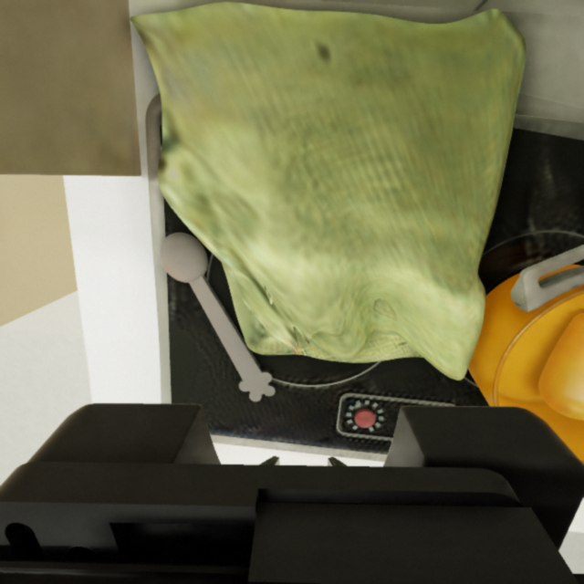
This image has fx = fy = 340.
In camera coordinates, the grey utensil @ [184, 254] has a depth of 17 centimetres.
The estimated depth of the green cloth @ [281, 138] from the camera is 14 centimetres.
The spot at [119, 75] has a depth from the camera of 14 centimetres.
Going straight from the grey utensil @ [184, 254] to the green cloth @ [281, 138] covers 7 centimetres.
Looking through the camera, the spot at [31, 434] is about 112 centimetres away.
